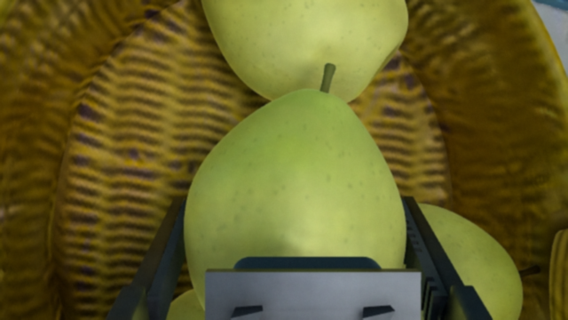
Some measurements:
| shallower of the surface at 316,115 and the surface at 555,141 | surface at 316,115 |
| the surface at 517,59 distance from lens (cm) | 20 |
| measured depth of the surface at 498,166 (cm) | 23 |
| the surface at 382,11 camera range (cm) | 18 |
| depth reading for the surface at 223,10 (cm) | 19 |
| Euclidean distance the surface at 498,166 to the surface at 555,141 (cm) | 3 |
